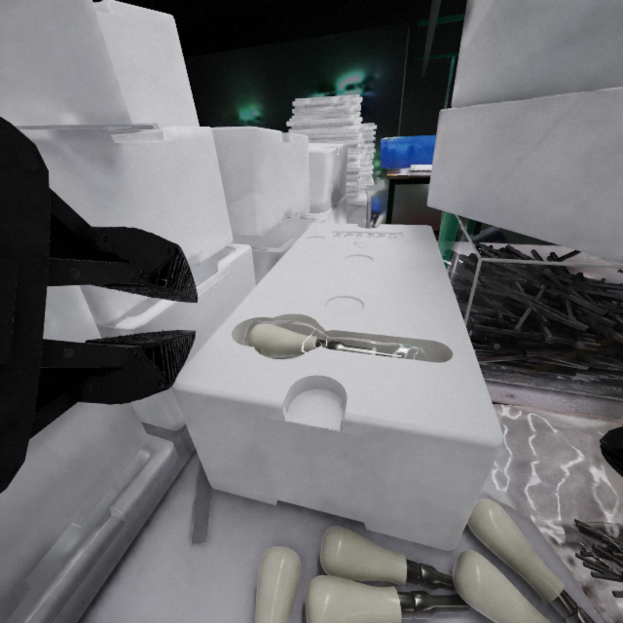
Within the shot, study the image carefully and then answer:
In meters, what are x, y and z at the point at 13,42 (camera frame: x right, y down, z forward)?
(-0.124, -0.112, 0.118)

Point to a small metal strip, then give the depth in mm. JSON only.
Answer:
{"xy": [200, 514], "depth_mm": 194}

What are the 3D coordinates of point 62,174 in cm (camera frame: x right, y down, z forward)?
(-12.7, -7.0, 14.6)

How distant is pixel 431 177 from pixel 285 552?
39.8cm

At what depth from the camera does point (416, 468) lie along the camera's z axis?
0.452 ft

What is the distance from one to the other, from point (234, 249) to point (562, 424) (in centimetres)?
33.0

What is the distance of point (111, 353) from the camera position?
10.8cm

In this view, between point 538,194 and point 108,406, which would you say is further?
point 538,194

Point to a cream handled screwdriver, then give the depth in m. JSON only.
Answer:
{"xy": [351, 608], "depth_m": 0.139}

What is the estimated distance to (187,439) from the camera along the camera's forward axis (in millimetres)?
253

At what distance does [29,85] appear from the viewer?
0.125 metres

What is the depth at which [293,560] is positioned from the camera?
0.156 metres

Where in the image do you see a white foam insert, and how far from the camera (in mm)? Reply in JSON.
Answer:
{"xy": [348, 335], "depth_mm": 189}

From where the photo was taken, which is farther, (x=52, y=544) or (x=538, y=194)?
(x=538, y=194)

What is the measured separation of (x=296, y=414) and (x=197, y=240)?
180mm

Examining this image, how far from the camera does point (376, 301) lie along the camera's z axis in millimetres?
219

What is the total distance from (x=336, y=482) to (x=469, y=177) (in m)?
0.321

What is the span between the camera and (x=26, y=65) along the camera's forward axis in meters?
0.123

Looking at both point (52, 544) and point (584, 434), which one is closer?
point (52, 544)

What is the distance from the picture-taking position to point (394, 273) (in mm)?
260
